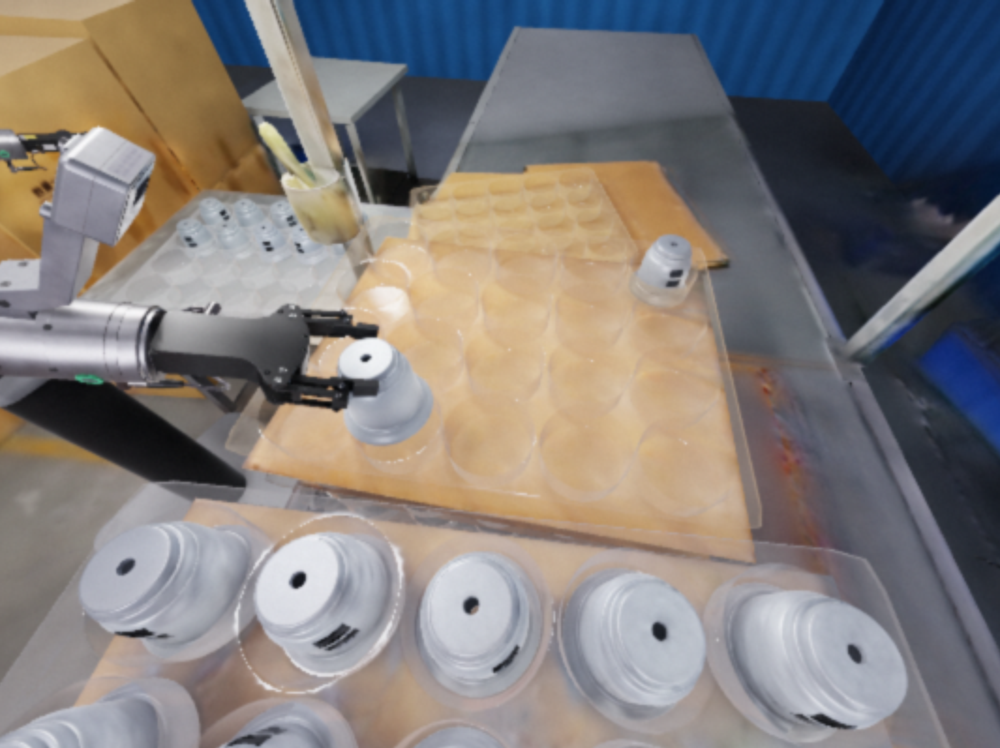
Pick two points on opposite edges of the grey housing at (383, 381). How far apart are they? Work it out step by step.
Physical size ~ 10.3 cm
Edges: (377, 339), (394, 444)
Apparent size = sqrt((394 - 377)**2 + (444 - 339)**2) = 106 px
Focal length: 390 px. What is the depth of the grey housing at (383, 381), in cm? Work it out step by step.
Distance = focal length * physical size / apparent size = 390 * 10.3 / 106 = 37.9 cm
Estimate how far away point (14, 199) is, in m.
1.042
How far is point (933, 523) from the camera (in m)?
0.650
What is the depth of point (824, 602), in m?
0.235
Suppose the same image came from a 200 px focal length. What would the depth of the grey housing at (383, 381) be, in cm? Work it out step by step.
Distance = focal length * physical size / apparent size = 200 * 10.3 / 106 = 19.4 cm
